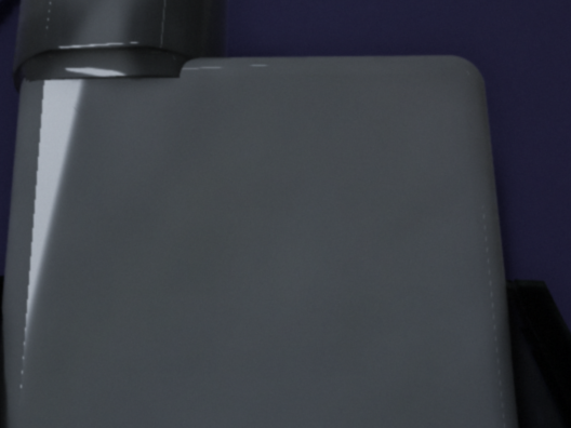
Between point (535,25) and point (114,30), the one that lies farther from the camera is point (535,25).
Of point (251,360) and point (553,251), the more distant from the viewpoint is point (553,251).
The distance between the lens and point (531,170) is 6 in.
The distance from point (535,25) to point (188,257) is 4 in.
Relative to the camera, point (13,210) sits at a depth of 4 in.
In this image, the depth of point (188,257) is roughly 4 in.
